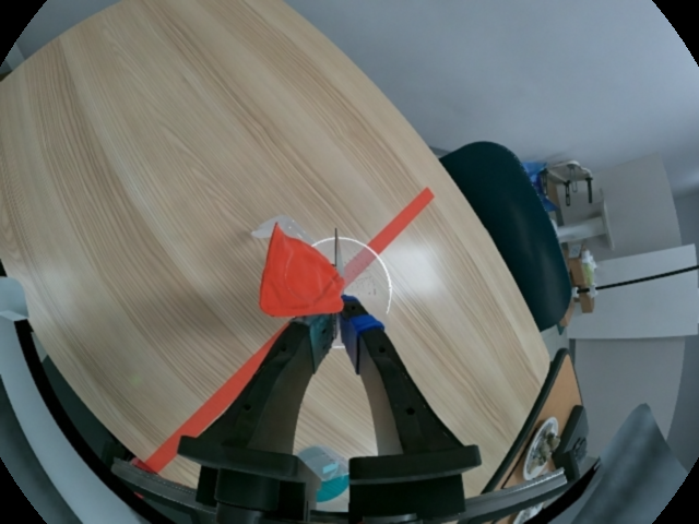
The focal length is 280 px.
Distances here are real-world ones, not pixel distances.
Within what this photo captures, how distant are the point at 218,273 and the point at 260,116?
0.668ft

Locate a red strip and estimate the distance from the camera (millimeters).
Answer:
(284, 281), 58 millimeters

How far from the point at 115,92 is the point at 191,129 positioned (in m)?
0.146

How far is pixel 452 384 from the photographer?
1.232ft

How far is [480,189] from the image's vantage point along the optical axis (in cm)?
47.3

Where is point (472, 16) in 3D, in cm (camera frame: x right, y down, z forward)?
(36.2, -72.2, 52.5)

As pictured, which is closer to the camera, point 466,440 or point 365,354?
point 365,354

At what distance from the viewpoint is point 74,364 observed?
6.97 inches

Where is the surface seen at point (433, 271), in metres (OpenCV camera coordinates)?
(0.120, 0.013, 0.384)

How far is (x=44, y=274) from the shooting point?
0.561 feet

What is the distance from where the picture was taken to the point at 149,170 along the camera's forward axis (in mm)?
242

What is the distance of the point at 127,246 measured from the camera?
225mm

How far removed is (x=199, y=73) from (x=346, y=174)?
256 mm

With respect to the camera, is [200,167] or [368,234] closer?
[200,167]

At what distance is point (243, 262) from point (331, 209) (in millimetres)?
123

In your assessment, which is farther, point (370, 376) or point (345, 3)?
point (345, 3)

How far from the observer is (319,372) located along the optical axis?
11.66 inches

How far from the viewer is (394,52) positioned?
710mm
